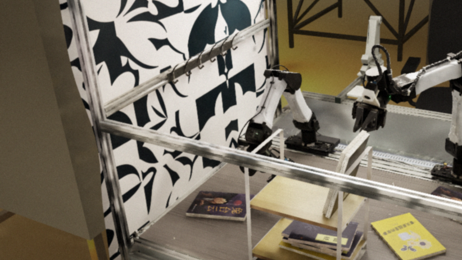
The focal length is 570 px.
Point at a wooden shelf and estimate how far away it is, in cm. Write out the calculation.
Position in the image: (277, 195)
Edge pixels: (246, 217), (366, 247)
Apparent span = √((366 − 246)² + (247 − 217)²) = 124 px
True span ≈ 37.3 cm
Depth = focal length × true span / apparent span = 570 × 37.3 / 124 = 171.5 cm
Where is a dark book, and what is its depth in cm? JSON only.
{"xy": [236, 204], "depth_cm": 197.2}
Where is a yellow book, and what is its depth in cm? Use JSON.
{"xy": [419, 246], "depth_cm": 171.8}
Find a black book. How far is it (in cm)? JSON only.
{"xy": [353, 153], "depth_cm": 144.6}
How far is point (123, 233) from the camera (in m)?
1.841
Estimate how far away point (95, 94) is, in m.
1.635
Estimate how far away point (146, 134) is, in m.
1.581
